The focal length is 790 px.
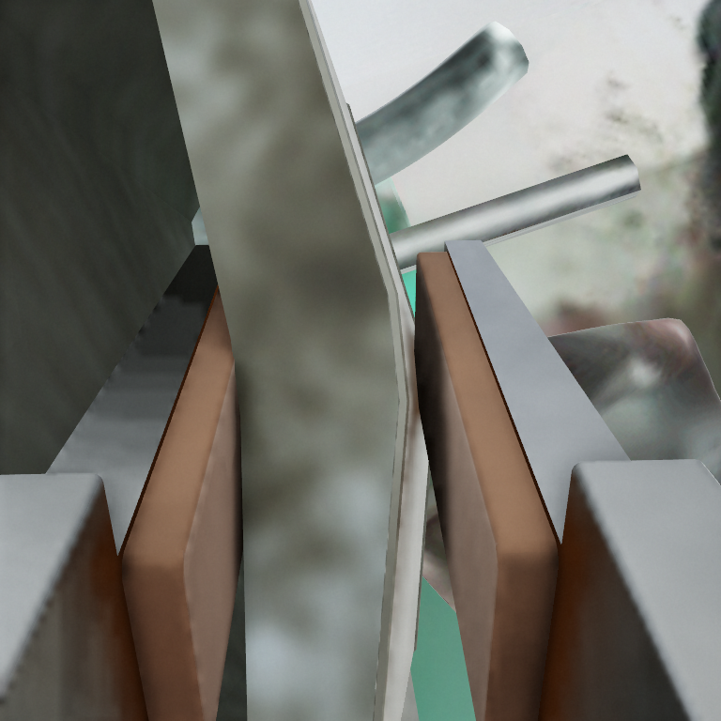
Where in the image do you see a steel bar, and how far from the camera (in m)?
(409, 242), 0.166 m

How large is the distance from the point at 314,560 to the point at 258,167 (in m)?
0.030

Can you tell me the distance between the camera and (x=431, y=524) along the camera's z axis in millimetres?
152

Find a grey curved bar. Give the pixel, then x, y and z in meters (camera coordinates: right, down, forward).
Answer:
(383, 131), at (0.005, -0.048, 0.166)

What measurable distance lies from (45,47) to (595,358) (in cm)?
10.5

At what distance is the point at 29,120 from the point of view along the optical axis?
83 millimetres

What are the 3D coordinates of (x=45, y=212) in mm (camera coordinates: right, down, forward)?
(-33, -16, 83)

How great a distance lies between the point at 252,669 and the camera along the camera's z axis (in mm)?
57

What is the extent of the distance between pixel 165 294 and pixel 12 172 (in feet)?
0.077

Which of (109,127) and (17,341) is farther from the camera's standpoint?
(109,127)

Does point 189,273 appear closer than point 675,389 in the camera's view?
Yes

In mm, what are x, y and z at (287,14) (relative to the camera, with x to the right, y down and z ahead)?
(-6, -27, 61)

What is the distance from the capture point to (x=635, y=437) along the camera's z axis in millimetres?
143

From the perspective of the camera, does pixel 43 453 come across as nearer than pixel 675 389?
Yes

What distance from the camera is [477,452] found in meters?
0.047

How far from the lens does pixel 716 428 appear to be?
0.144 metres

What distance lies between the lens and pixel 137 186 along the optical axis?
0.369ft

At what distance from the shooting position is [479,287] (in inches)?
2.73

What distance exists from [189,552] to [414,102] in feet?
0.469
